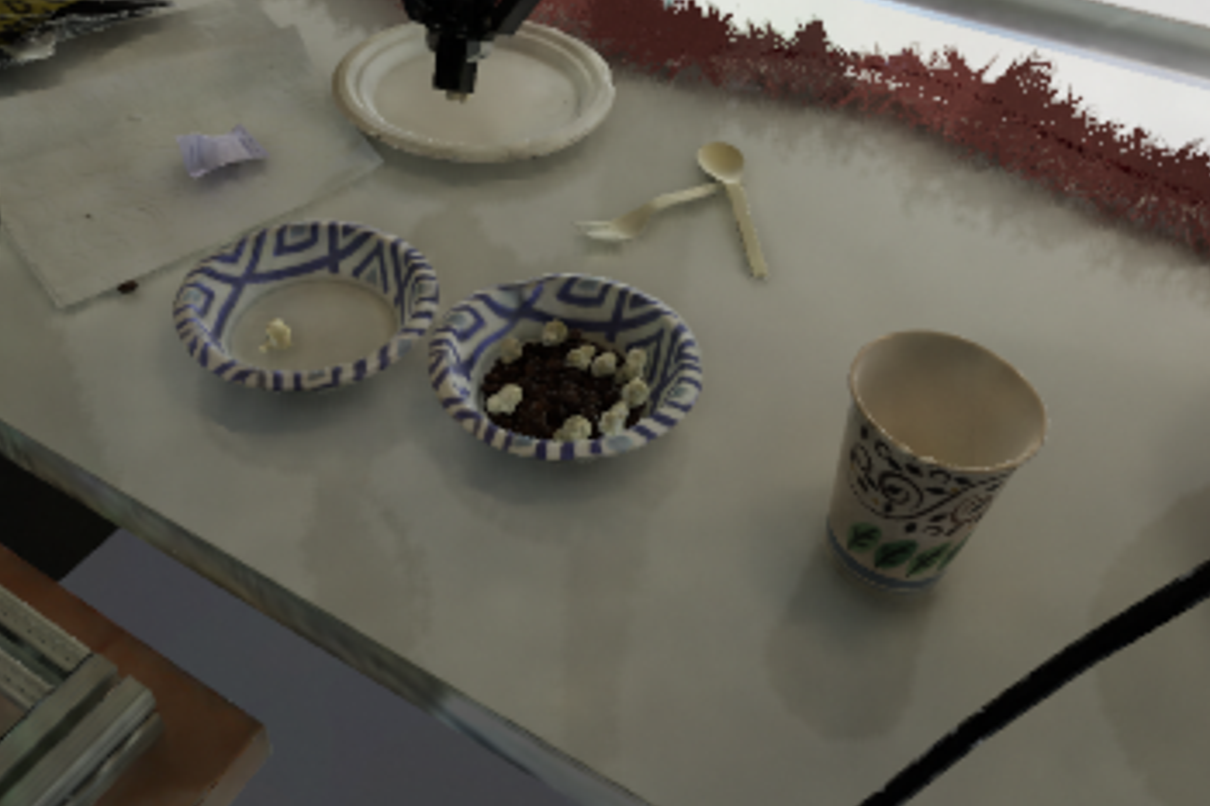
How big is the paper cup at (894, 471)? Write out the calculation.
Physical size: about 12.6 cm
Edges: (829, 557), (988, 349)
Size in pixels = sqrt((988 - 829)^2 + (557 - 349)^2) = 262 px
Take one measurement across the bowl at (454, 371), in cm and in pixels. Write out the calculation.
Physical size: about 14.8 cm
Edges: (429, 368), (700, 368)
Size in pixels = 700 - 429 = 271 px
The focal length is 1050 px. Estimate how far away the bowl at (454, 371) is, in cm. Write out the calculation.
Depth = focal length * physical size / size in pixels = 1050 * 14.8 / 271 = 57.3 cm
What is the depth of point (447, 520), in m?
0.538
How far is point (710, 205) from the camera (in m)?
0.757
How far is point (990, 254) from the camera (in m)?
0.725
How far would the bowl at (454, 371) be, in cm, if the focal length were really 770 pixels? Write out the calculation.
Depth = focal length * physical size / size in pixels = 770 * 14.8 / 271 = 42.1 cm
